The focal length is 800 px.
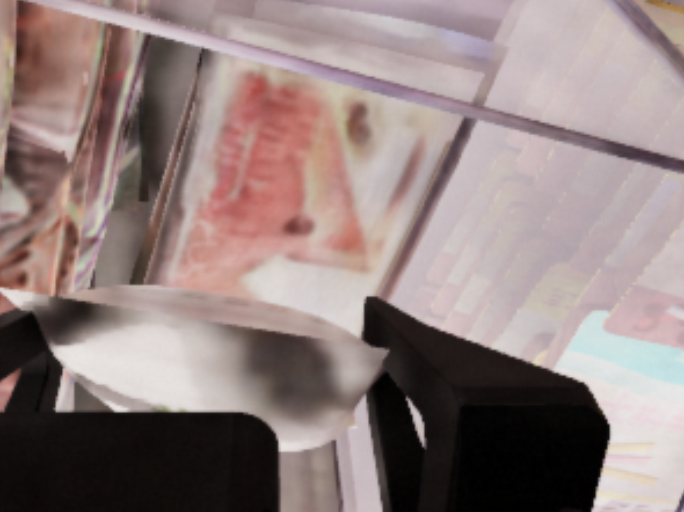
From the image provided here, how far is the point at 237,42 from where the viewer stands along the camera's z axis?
139 millimetres

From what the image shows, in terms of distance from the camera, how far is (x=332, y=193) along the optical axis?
317 millimetres

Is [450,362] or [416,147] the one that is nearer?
[450,362]

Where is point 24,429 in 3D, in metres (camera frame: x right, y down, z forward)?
(-0.039, 0.021, 0.096)

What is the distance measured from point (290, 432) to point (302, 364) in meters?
0.026

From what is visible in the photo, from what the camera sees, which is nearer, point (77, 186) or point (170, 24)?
point (170, 24)

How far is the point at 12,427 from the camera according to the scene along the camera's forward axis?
0.314 ft

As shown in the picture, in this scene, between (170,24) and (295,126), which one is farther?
(295,126)

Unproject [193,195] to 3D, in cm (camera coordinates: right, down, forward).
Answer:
(-5.8, -2.4, 30.5)

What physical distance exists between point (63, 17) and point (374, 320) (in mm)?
159

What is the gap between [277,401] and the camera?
6.41 inches

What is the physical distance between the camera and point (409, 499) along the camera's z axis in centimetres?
15.2

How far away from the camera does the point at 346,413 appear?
0.567ft

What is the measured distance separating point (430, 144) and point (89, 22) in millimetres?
135

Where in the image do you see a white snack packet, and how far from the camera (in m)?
(168, 344), 0.155 m

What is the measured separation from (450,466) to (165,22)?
3.39 inches

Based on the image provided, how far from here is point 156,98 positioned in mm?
324

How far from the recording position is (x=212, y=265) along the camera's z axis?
326 mm
